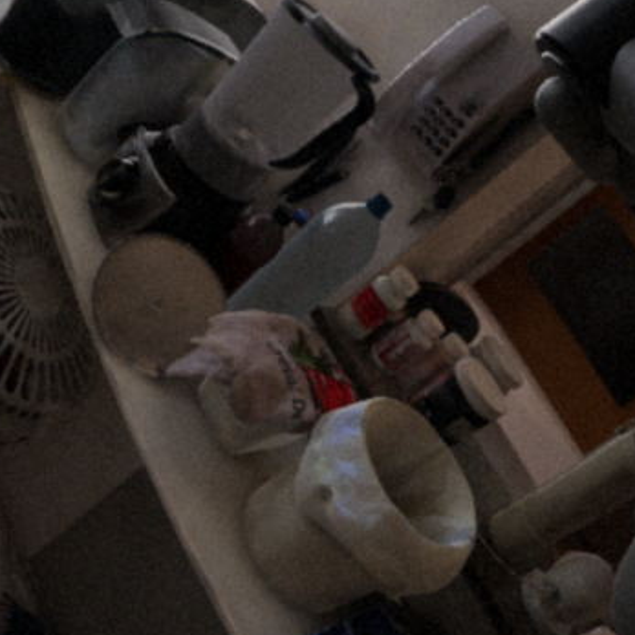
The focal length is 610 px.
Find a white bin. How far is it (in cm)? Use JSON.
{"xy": [344, 535], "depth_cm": 54.4}
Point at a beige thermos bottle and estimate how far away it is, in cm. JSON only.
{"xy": [624, 471], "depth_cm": 66.1}
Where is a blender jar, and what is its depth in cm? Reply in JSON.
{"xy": [315, 64], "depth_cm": 68.0}
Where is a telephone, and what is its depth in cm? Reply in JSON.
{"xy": [394, 107], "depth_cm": 75.4}
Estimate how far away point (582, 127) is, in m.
0.315
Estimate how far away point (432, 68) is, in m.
0.721
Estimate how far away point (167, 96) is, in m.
0.818
